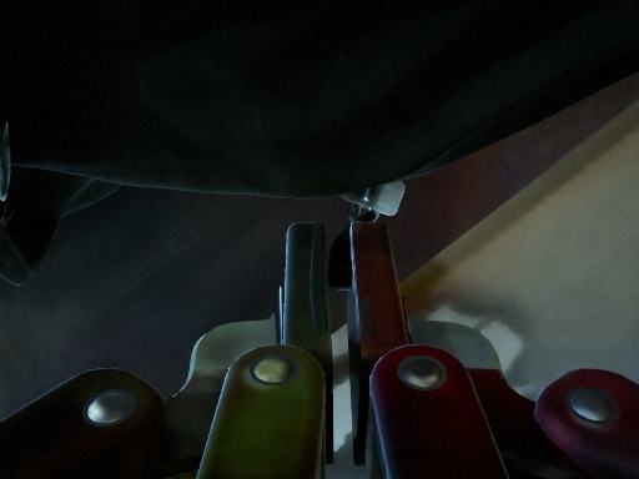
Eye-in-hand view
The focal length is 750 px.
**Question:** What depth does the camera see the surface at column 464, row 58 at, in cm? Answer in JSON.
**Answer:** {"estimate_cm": 10.9}

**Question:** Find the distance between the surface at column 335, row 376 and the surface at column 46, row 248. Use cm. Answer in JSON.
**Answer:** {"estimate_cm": 19.8}

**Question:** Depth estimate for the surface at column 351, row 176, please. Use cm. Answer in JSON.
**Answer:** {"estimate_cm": 13.5}

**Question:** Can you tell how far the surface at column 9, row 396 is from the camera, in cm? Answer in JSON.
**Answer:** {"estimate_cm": 34.6}

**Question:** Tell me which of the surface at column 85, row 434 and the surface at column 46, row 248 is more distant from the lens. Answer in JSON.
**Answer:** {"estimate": "surface at column 46, row 248"}

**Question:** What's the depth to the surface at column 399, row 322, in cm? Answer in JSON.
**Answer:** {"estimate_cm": 10.2}

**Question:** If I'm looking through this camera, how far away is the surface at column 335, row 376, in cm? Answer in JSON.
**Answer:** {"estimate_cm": 40.1}

